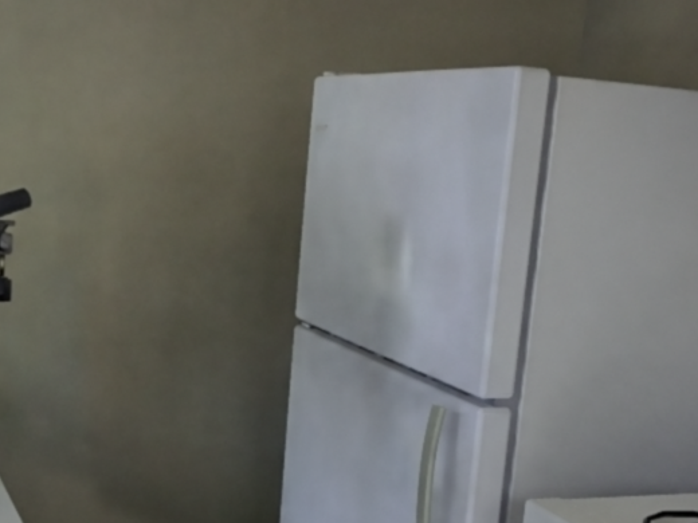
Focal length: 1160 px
**Of pixel (191, 437) and pixel (435, 208), which lies nearer to the camera?**
pixel (435, 208)

**What's the distance from my viewpoint to pixel (26, 370)? (Unit: metres) Roughly is fine.**
2.5m

**Tell me the distance from the viewpoint to pixel (293, 144). (Unit: metres) Roughly is fine.**
2.8m

